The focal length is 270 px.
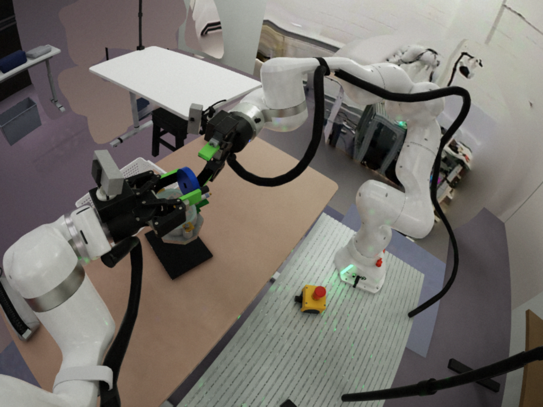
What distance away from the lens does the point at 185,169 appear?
443 mm

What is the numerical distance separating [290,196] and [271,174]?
128mm

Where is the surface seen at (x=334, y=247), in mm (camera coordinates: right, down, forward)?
(247, 172, 1014)

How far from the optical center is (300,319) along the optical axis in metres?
0.796

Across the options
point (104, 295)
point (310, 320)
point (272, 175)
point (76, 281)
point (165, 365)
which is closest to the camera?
point (76, 281)

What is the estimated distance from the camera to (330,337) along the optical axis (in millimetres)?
773

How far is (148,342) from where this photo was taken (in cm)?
55.1

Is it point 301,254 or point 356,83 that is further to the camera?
point 301,254

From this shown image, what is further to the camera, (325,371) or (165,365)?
(325,371)

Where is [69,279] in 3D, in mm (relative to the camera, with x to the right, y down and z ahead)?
(-233, 87, 234)

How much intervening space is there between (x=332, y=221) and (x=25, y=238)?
1040 millimetres

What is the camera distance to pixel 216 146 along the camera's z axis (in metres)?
0.468

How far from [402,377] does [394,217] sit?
4.181 feet

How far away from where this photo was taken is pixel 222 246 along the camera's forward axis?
782 millimetres

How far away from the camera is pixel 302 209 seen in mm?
944

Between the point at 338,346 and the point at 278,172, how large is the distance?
2.238 ft

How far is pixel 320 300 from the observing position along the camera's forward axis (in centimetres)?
79.6

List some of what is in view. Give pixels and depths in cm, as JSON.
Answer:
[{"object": "white desk", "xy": [142, 68], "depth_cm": 156.3}, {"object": "emergency stop button", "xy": [312, 304], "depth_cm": 78.2}, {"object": "blue disc", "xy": [186, 174], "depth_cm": 43.6}]
